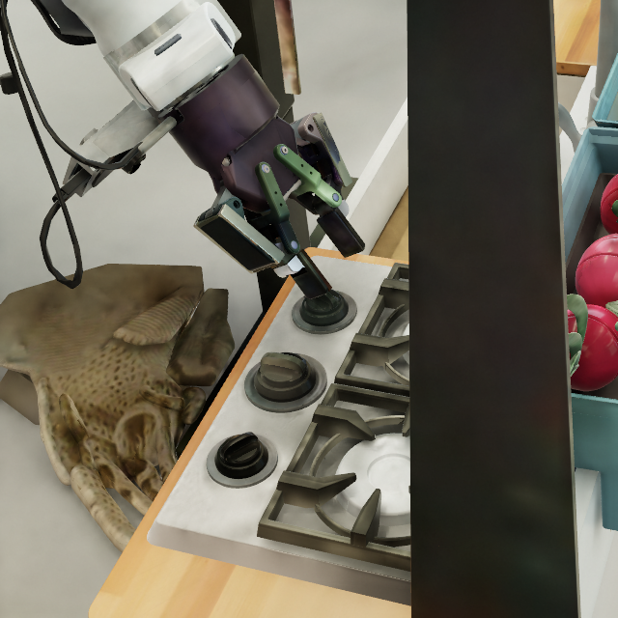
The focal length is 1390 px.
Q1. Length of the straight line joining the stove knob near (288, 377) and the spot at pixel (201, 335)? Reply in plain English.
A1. Roughly 0.858 meters.

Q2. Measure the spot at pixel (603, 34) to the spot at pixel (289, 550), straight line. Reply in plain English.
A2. Straight line: 0.489 meters.

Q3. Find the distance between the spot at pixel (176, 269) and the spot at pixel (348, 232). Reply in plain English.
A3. Just about 0.874 meters.

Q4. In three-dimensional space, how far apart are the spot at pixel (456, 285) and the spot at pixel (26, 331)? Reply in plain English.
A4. Around 1.295 meters, point to point.

